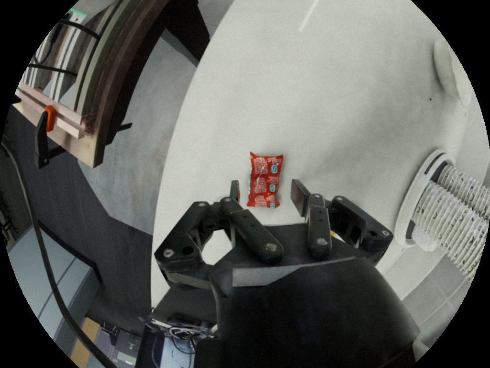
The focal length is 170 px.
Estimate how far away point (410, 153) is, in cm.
18.2
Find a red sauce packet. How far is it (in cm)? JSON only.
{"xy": [258, 188], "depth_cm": 18.4}
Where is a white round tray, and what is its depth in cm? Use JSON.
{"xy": [433, 162], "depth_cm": 16.4}
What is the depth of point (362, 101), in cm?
15.3
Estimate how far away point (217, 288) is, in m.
0.061
